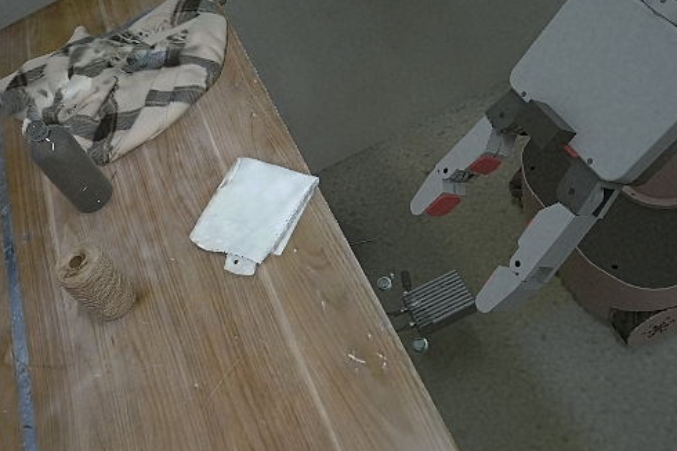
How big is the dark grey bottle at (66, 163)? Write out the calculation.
Actual size ~ 16.8 cm
Edges: (30, 123), (104, 206)
Apparent size = sqrt((104 - 30)**2 + (206 - 123)**2) = 111 px
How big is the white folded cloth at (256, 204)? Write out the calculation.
Actual size ~ 16.5 cm
Edges: (223, 266), (277, 166)
Apparent size = sqrt((277 - 223)**2 + (266 - 166)**2) = 114 px
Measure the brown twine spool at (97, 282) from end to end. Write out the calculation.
Actual size ~ 12.1 cm
Edges: (66, 249), (127, 314)
Apparent size = sqrt((127 - 66)**2 + (314 - 249)**2) = 89 px
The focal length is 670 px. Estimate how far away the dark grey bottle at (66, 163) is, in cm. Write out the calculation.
Depth = focal length * actual size / apparent size = 670 * 16.8 / 111 = 101.4 cm
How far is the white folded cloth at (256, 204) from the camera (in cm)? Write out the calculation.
Depth = focal length * actual size / apparent size = 670 * 16.5 / 114 = 97.0 cm
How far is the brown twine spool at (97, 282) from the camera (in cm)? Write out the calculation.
Depth = focal length * actual size / apparent size = 670 * 12.1 / 89 = 91.1 cm
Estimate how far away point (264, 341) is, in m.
0.816
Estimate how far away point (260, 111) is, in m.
1.056
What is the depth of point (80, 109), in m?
1.133
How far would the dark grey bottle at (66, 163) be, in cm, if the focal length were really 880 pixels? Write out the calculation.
Depth = focal length * actual size / apparent size = 880 * 16.8 / 111 = 133.2 cm
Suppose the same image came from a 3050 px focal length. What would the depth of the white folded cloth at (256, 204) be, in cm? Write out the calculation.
Depth = focal length * actual size / apparent size = 3050 * 16.5 / 114 = 441.4 cm
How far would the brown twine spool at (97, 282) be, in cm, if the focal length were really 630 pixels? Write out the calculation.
Depth = focal length * actual size / apparent size = 630 * 12.1 / 89 = 85.7 cm
